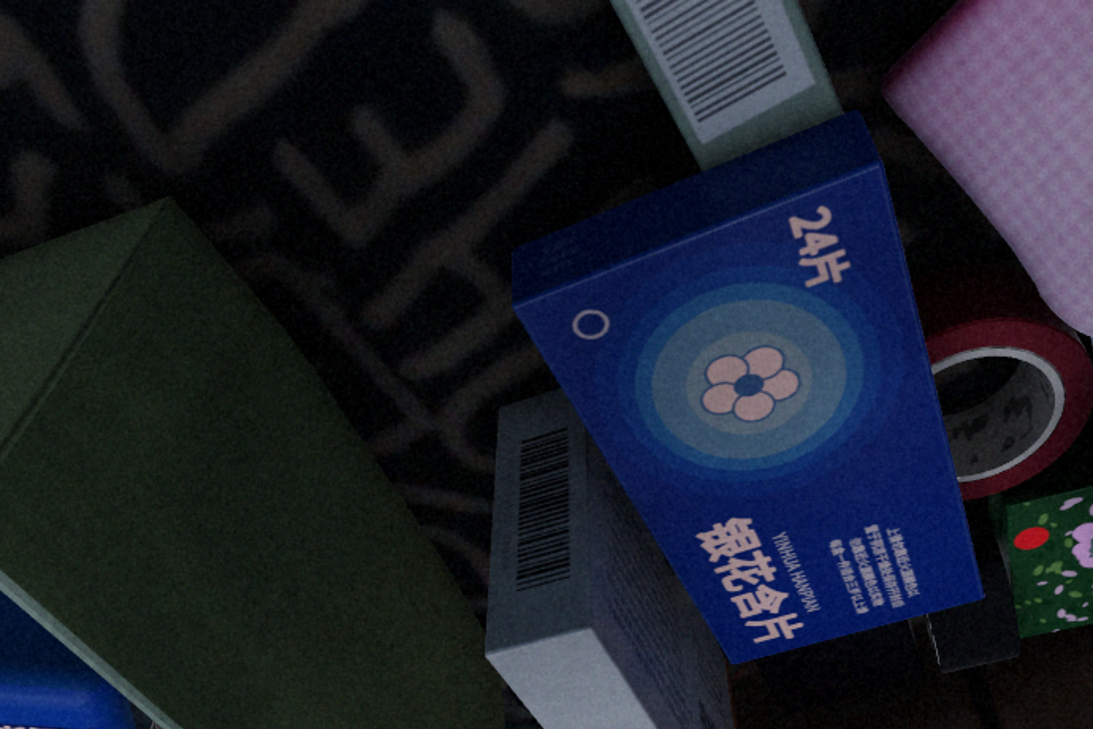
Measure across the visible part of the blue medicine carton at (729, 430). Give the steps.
True span ≈ 5.5 cm
Opposite edges: (616, 477), (926, 350)
Apparent span = √((926 - 616)² + (477 - 350)²) = 335 px
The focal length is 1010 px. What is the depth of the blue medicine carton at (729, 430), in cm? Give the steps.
Distance = focal length · true span / apparent span = 1010 · 5.5 / 335 = 16.6 cm
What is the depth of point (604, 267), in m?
0.144
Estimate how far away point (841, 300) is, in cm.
14.9
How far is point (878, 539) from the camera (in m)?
0.192
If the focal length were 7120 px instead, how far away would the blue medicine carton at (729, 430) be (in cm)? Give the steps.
Distance = focal length · true span / apparent span = 7120 · 5.5 / 335 = 116.9 cm
